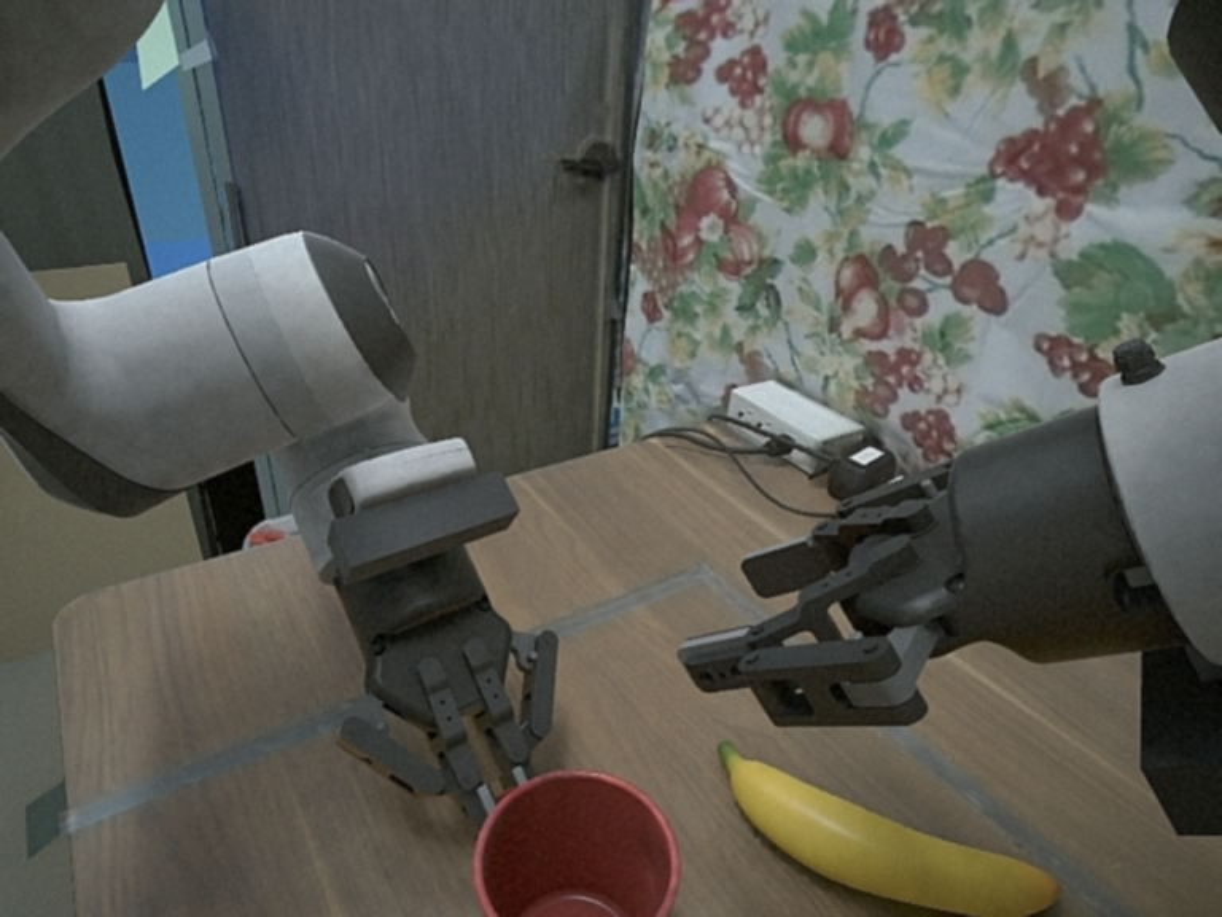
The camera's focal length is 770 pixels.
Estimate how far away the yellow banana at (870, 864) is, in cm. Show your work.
True span: about 3.9 cm
Endpoints: (860, 889), (889, 820)
Span in pixels = sqrt((889 - 860)^2 + (889 - 820)^2) = 75 px
Distance from the camera = focal length * true span / span in pixels = 770 * 3.9 / 75 = 40.0 cm
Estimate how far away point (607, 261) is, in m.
2.092
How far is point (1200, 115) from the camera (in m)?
0.512
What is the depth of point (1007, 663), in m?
0.587
